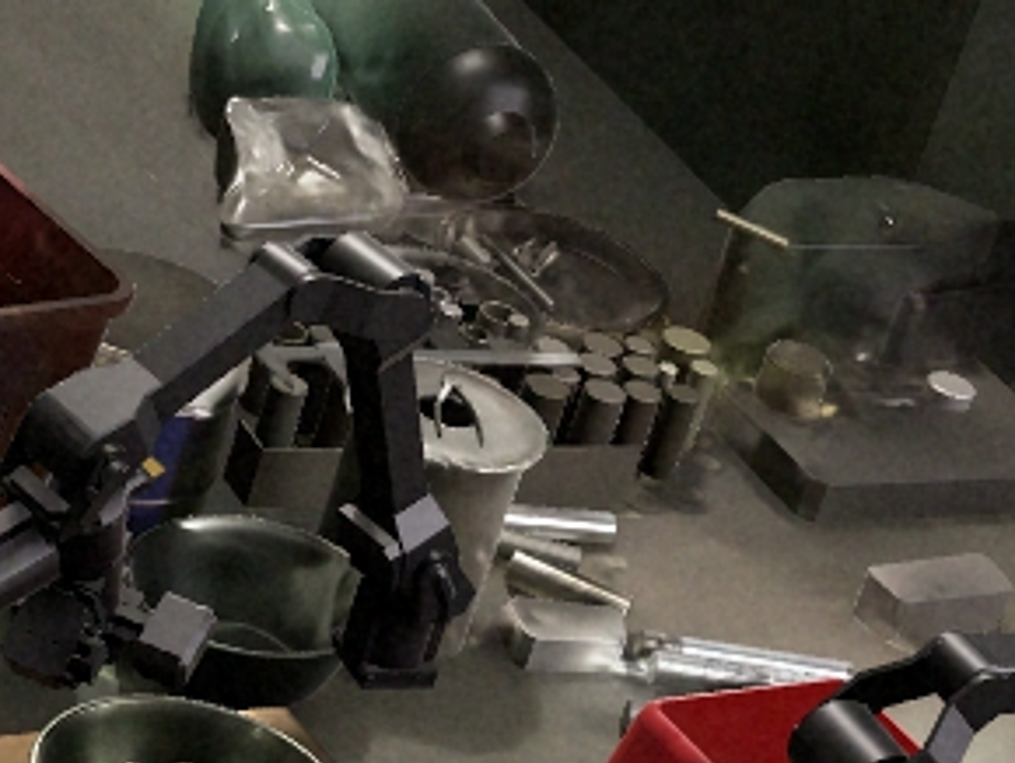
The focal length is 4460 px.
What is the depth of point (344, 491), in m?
3.698
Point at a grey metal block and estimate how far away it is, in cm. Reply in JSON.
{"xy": [960, 596], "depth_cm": 398.5}
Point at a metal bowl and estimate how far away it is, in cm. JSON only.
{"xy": [71, 747], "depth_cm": 293.3}
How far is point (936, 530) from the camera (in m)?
4.177
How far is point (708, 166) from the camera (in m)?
4.701
